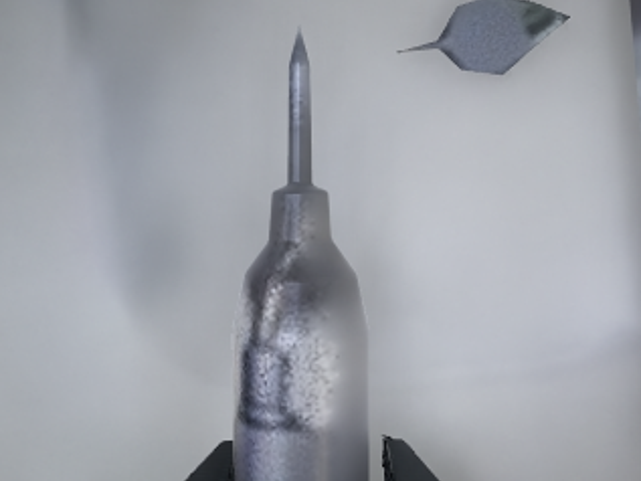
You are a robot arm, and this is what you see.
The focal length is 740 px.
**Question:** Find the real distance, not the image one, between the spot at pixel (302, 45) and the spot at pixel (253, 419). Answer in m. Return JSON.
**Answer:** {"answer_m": 0.052}

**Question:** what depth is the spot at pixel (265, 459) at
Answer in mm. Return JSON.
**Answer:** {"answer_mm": 99}

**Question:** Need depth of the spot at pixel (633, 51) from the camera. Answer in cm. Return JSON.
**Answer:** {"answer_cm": 13.4}

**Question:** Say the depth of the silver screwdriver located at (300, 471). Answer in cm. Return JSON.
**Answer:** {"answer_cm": 9.9}

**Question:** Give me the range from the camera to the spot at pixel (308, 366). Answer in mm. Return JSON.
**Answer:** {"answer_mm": 97}

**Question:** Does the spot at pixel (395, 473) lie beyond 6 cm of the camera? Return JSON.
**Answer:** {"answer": true}

